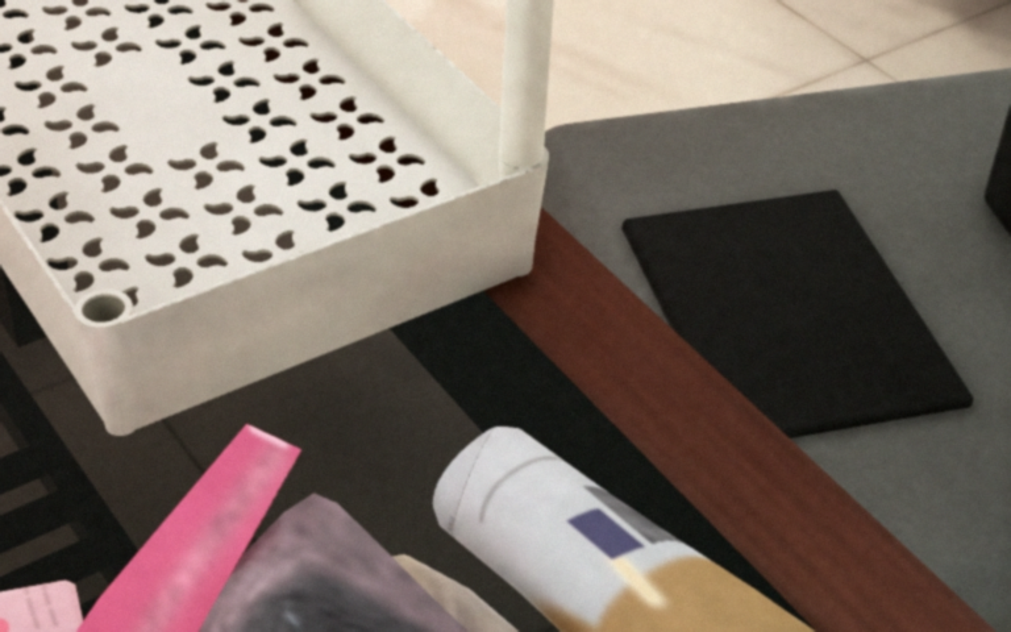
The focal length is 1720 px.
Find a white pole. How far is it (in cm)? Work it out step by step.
Location: (524, 54)
Edges: (503, 82), (547, 84)
Size in pixels = √((547 − 503)² + (84 − 82)²) = 44 px
Physical size ≈ 1.6 cm
Distance = focal length × physical size ÷ size in pixels = 1720 × 1.6 ÷ 44 = 62.5 cm
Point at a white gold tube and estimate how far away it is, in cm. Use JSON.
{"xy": [570, 537], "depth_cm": 53.8}
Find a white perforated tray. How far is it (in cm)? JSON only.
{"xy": [307, 295], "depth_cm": 61.4}
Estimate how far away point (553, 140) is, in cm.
116.5
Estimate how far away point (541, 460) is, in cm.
55.7
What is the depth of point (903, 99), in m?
1.211
